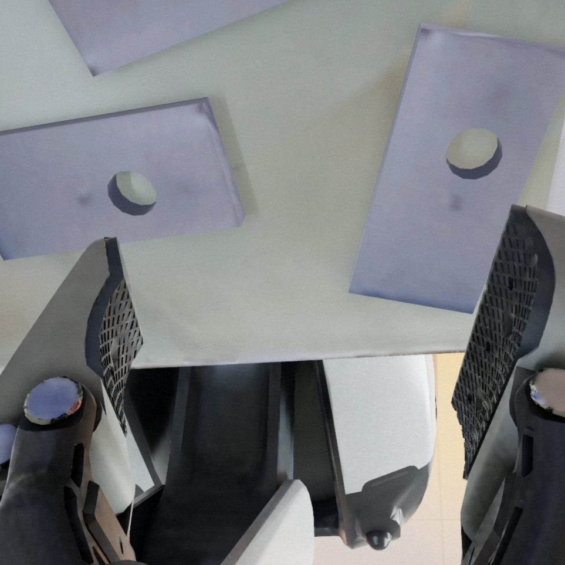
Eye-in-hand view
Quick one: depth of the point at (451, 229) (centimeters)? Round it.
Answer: 21 centimetres
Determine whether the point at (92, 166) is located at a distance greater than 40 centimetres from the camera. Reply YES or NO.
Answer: NO
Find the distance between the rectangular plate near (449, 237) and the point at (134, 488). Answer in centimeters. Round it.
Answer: 15 centimetres
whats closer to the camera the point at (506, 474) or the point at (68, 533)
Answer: the point at (68, 533)
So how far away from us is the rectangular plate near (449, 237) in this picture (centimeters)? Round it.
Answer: 21 centimetres
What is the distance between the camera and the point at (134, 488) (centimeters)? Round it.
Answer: 11 centimetres
